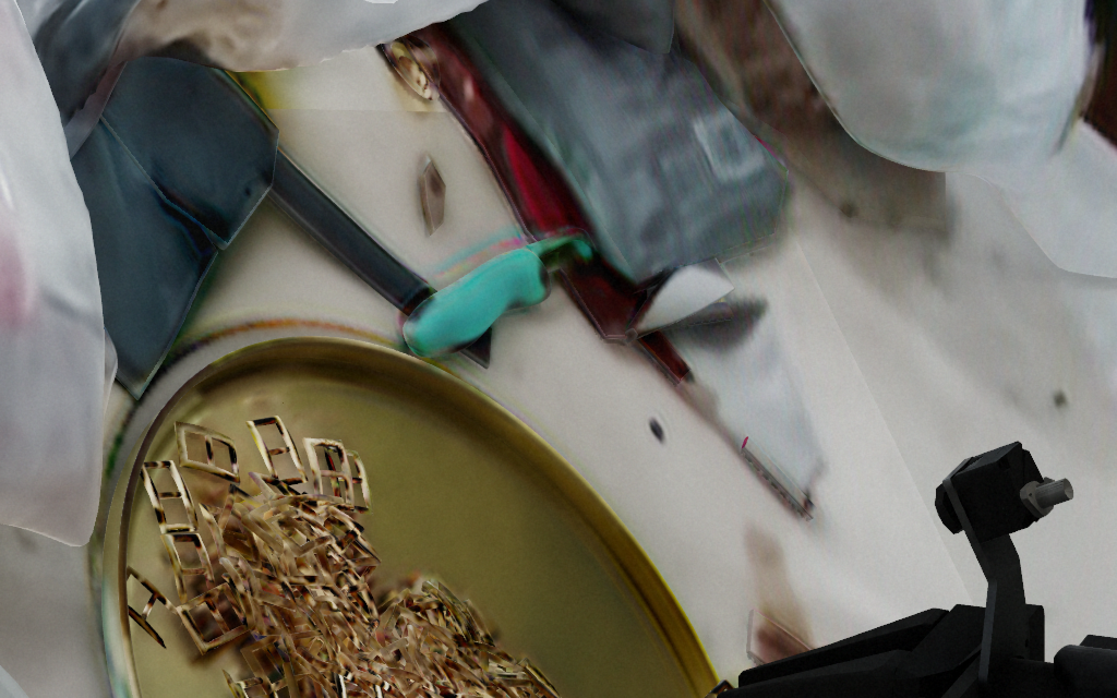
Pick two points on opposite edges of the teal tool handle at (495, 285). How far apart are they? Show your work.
Actual size ≈ 2.3 cm
Edges: (482, 264), (510, 309)
Size in the image = √((510 - 482)² + (309 - 264)²) = 53 px
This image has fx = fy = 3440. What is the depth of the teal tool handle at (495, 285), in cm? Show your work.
Depth = focal length × actual size / size in the image = 3440 × 2.3 / 53 = 149.3 cm
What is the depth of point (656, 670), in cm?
143.4
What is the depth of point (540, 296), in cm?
150.0
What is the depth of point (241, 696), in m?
1.231
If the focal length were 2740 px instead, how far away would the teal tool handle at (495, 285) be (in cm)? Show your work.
Depth = focal length × actual size / size in the image = 2740 × 2.3 / 53 = 118.9 cm
